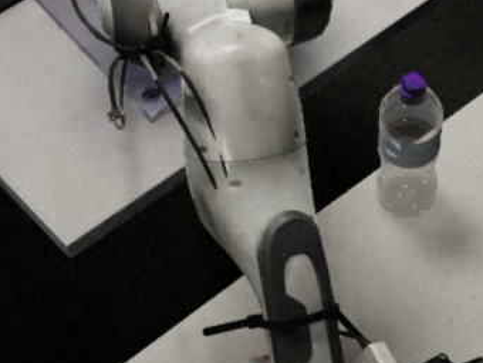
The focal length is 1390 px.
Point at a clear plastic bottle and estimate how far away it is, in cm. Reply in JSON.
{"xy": [401, 188], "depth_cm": 165.2}
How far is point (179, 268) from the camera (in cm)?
246.9
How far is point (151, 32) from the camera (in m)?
1.240
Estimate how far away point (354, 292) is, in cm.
164.2
